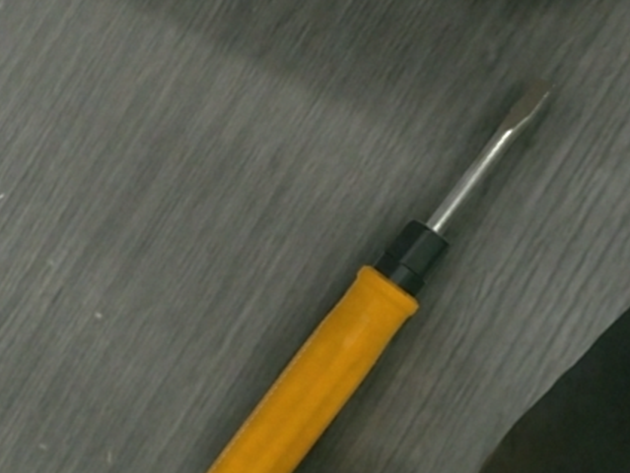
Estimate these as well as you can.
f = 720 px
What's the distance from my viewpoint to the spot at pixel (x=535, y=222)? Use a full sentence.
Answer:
The camera sees the spot at pixel (x=535, y=222) at a depth of 18.8 centimeters.
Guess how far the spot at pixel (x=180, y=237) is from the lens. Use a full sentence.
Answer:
Looking through the camera, the spot at pixel (x=180, y=237) is about 22.0 centimeters away.
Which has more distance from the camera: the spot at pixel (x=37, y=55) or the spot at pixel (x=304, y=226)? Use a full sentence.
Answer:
Of the spot at pixel (x=304, y=226) and the spot at pixel (x=37, y=55), the camera is farther from the spot at pixel (x=37, y=55).
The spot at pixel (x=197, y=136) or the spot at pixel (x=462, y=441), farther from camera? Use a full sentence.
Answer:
Of the spot at pixel (x=197, y=136) and the spot at pixel (x=462, y=441), the camera is farther from the spot at pixel (x=197, y=136).
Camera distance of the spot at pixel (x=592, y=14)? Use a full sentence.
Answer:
Relative to the camera, the spot at pixel (x=592, y=14) sits at a depth of 19.7 centimeters.
